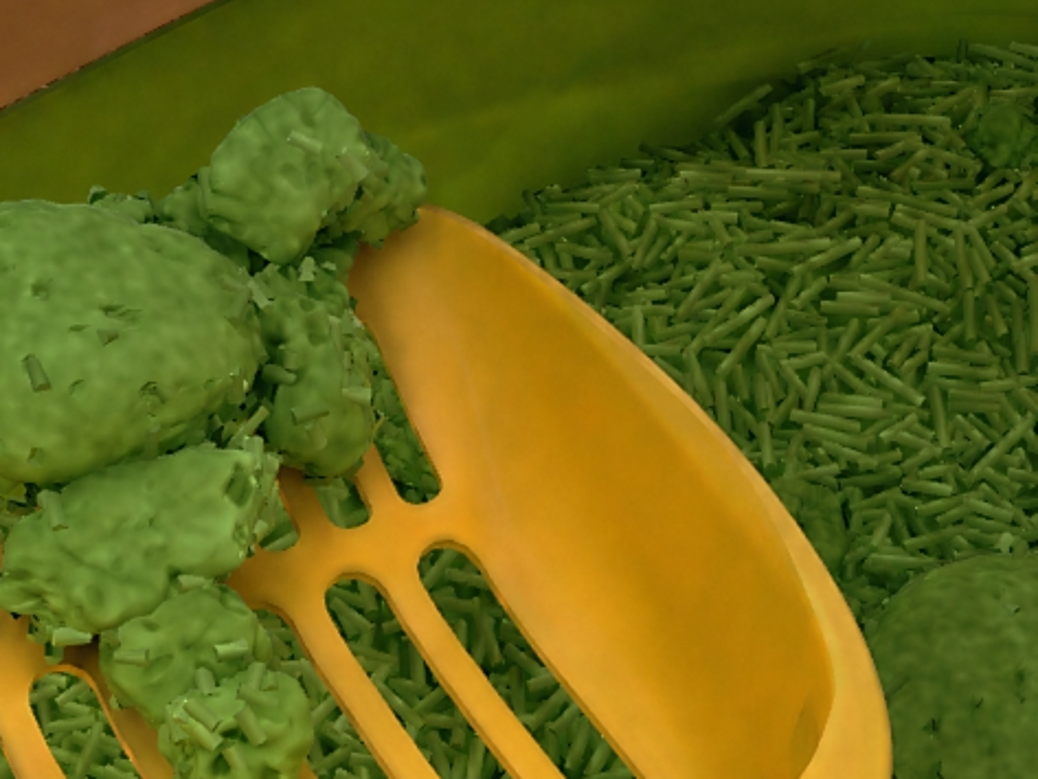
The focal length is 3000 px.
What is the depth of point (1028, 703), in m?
0.373
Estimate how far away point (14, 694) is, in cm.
29.2
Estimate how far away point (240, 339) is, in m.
0.296
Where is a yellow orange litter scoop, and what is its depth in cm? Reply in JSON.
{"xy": [668, 545], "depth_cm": 30.0}
